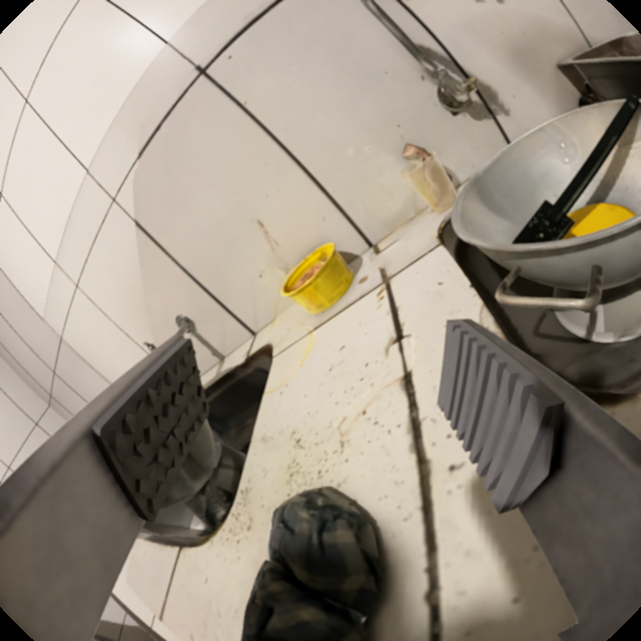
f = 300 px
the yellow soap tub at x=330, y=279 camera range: 441 mm
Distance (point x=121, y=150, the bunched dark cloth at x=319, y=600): 721 mm
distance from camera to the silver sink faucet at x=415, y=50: 288 mm
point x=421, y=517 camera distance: 144 mm
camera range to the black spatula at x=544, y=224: 260 mm
